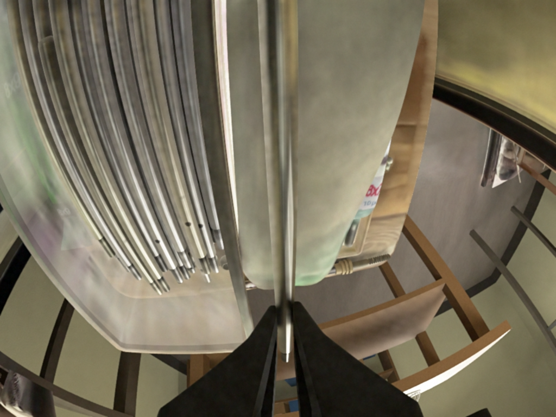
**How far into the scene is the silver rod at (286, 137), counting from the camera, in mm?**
The depth is 53 mm.

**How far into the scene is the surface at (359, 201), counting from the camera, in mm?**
The depth is 152 mm.

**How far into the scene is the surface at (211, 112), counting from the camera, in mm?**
The depth is 65 mm.

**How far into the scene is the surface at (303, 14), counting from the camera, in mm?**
The depth is 81 mm.

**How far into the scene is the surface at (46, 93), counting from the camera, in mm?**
The depth is 72 mm.

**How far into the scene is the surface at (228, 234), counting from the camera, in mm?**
The depth is 92 mm.

